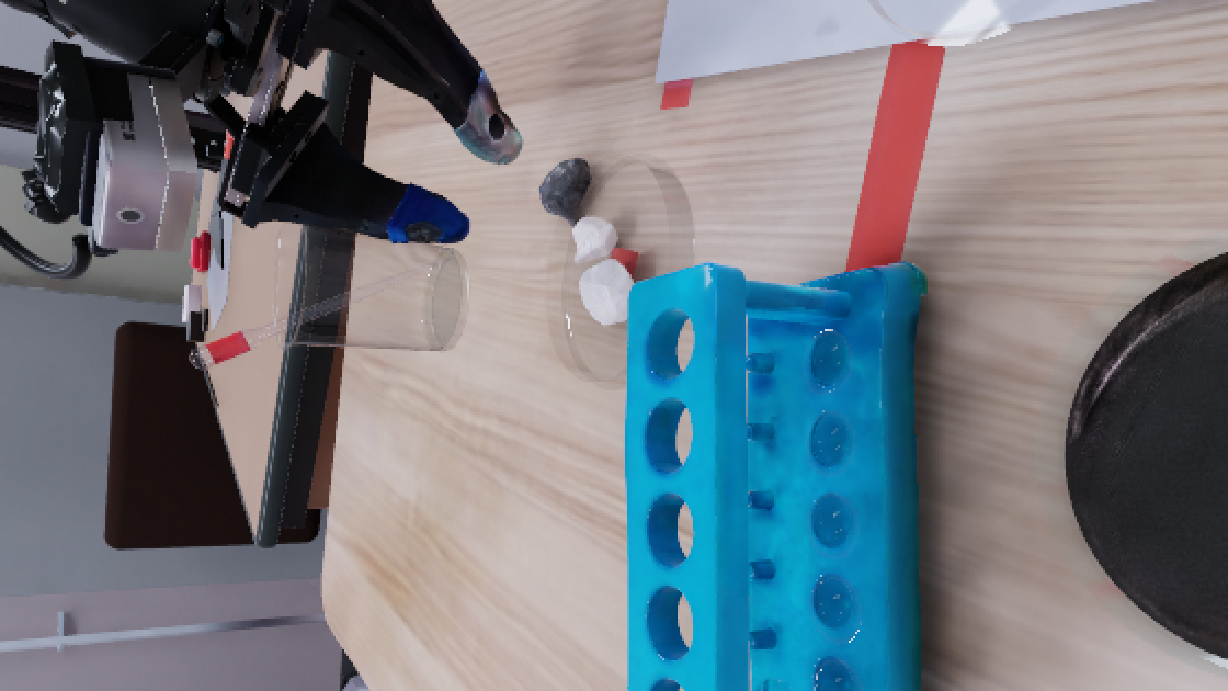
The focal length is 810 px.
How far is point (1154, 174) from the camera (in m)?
0.181
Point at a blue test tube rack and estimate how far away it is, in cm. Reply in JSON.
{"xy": [823, 499], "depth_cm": 23.5}
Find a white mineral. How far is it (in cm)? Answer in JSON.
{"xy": [606, 303], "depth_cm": 33.2}
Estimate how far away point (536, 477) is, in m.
0.407
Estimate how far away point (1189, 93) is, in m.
0.176
